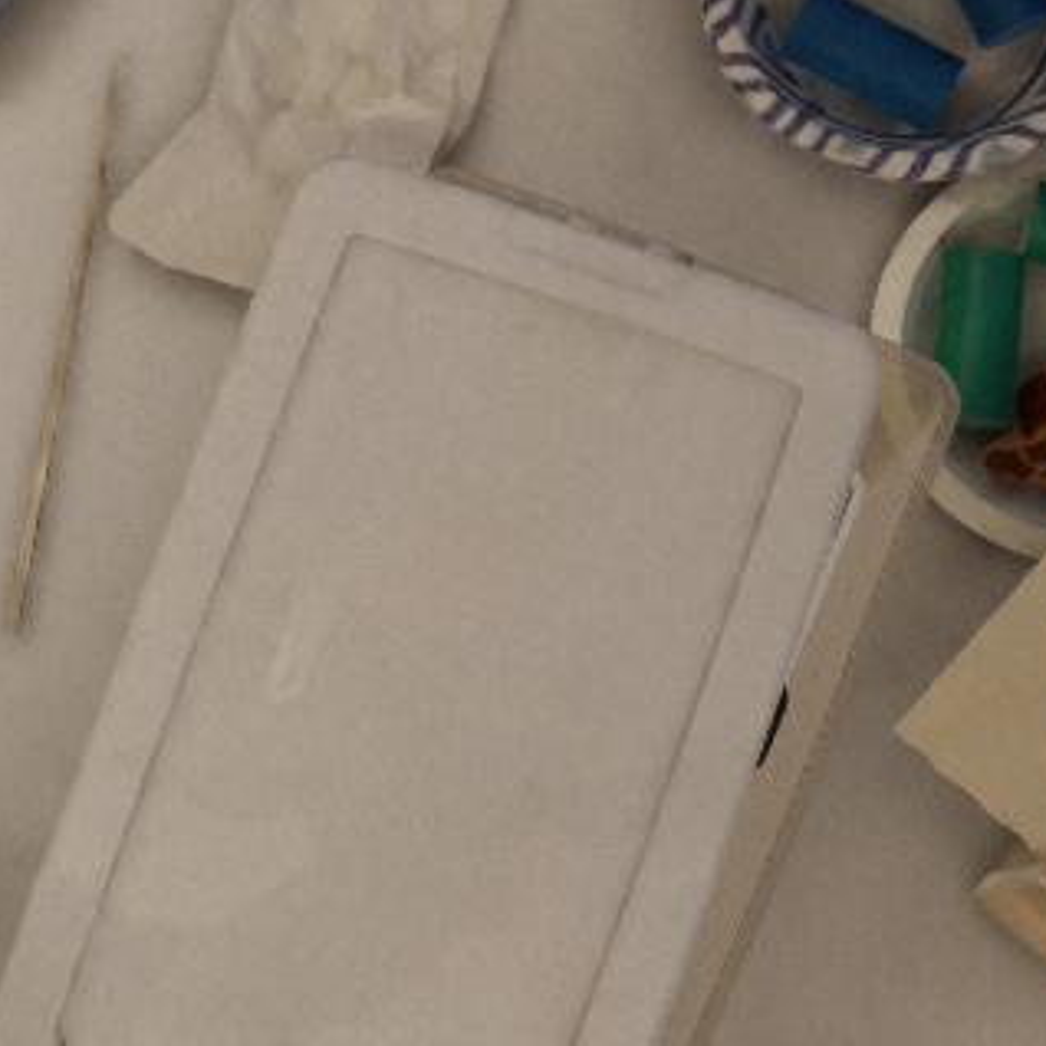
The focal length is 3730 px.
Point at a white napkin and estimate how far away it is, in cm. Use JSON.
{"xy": [370, 41], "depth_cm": 135.7}
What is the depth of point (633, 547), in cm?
120.2
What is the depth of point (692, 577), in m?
1.20
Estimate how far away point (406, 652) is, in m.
1.21
